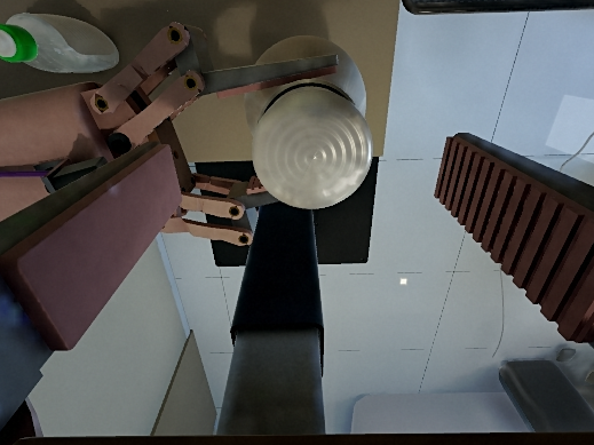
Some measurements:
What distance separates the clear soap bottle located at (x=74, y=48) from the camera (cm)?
~29.2cm
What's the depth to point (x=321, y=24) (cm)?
~35.7cm
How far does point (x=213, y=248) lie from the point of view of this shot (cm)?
~107.9cm
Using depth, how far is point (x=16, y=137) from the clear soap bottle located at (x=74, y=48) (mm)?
~224mm
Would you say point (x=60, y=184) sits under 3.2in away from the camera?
no
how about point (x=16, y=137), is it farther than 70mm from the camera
yes
